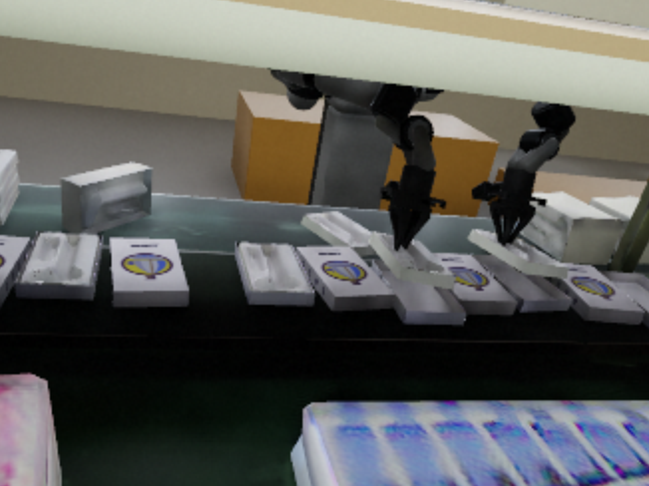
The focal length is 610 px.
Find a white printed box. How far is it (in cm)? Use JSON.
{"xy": [150, 267], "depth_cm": 96.9}
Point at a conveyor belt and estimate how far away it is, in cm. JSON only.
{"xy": [217, 315], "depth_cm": 92.6}
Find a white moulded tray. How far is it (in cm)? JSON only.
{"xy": [417, 257], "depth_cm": 106.0}
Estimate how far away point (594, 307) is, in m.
1.08
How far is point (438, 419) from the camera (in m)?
0.66
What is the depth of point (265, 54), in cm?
30.4
